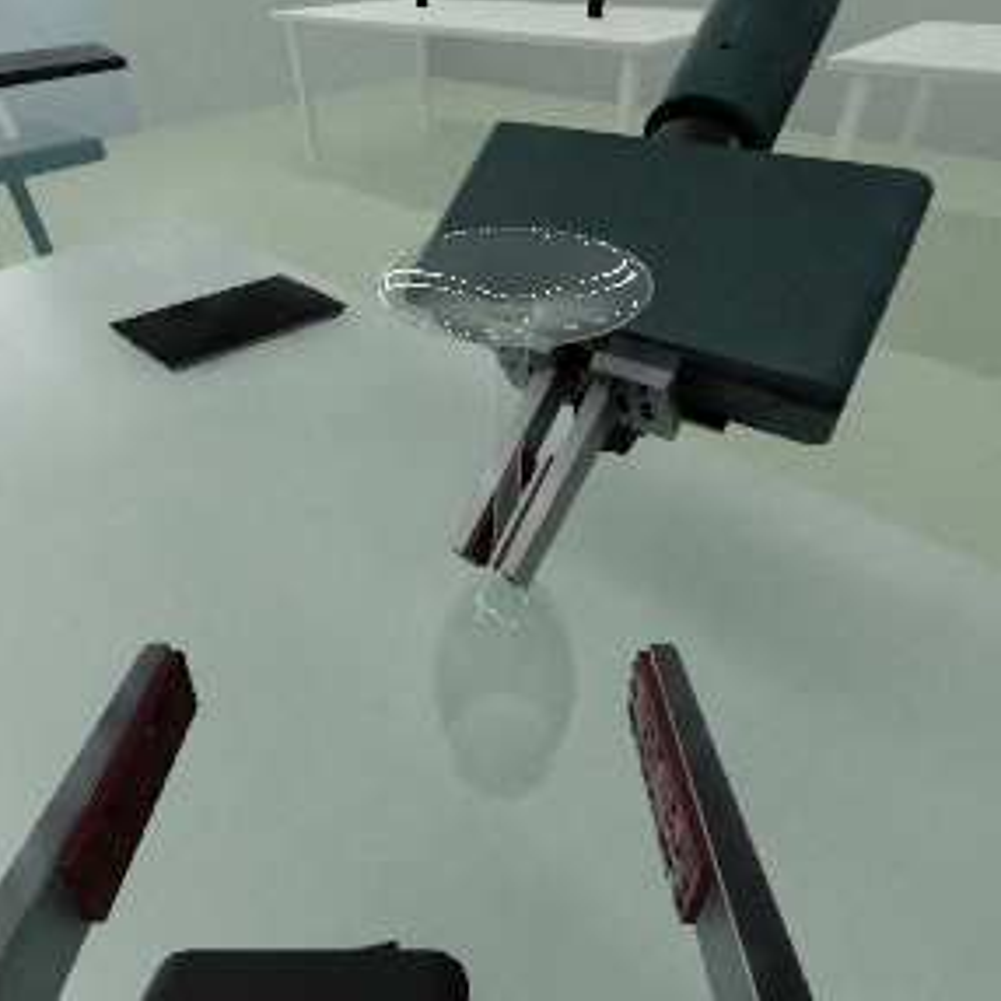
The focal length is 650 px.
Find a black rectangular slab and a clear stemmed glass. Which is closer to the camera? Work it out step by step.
Black rectangular slab: at (162, 330), depth: about 66.5 cm
Clear stemmed glass: at (502, 628), depth: about 21.7 cm
Comparison: 21.7 < 66.5
Closer to the camera: clear stemmed glass
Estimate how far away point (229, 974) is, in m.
0.047
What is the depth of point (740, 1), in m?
0.237
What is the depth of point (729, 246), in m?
0.198
